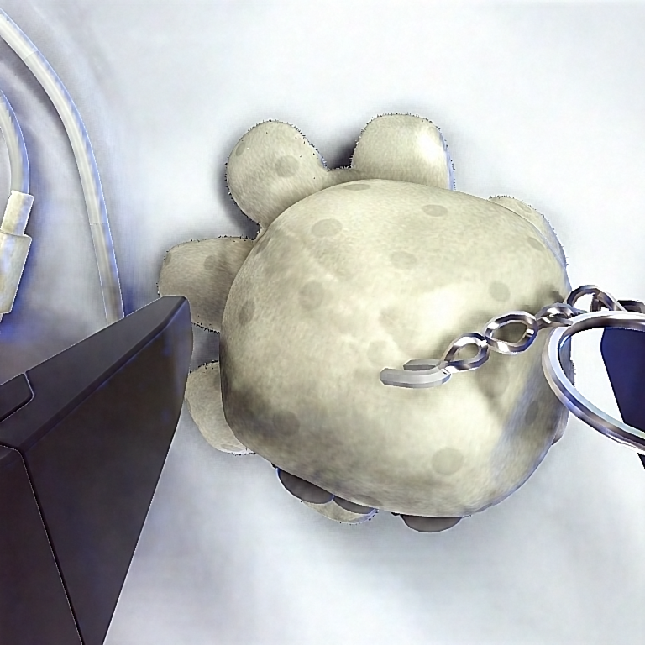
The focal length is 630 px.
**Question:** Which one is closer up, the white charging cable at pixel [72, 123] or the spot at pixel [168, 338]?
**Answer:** The spot at pixel [168, 338].

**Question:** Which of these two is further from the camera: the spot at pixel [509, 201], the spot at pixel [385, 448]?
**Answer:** The spot at pixel [509, 201].

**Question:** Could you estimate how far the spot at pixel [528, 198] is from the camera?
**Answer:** 143 millimeters.

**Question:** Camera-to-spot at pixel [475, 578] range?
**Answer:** 149 millimeters.

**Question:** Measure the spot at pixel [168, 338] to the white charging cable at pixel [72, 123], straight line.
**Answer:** 64 millimeters.

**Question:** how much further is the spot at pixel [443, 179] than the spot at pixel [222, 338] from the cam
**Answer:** 23 millimeters.

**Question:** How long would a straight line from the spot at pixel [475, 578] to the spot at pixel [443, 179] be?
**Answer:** 92 millimeters.

